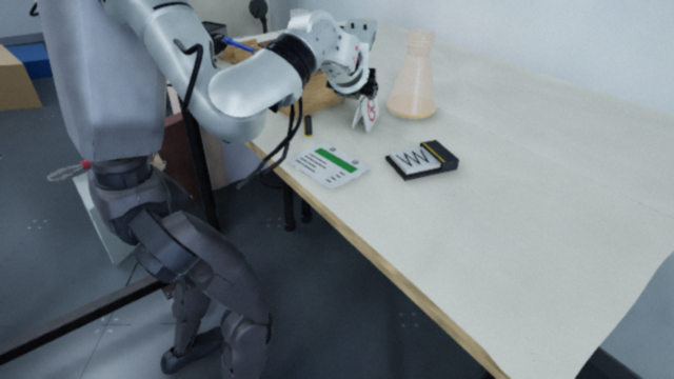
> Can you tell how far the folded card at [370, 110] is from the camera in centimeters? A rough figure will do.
76
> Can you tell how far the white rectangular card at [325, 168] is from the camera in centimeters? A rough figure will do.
64
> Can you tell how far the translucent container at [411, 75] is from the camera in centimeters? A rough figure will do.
76
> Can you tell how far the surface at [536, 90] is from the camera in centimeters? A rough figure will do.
94
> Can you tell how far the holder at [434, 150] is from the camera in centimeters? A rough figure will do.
66
